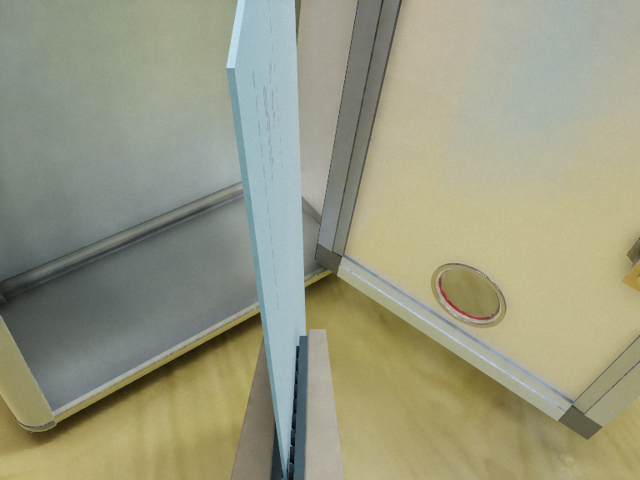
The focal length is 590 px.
What's the camera's distance to the light blue sheet at (280,302)? Reply in plain English. 8.8 centimeters or so.
How long would a straight line from the light blue sheet at (280,302) to pixel (577,281) be? Reply in plain English. Close to 20.9 centimeters.
So is pixel (577,281) further from the camera than 30 centimeters, would you say? no
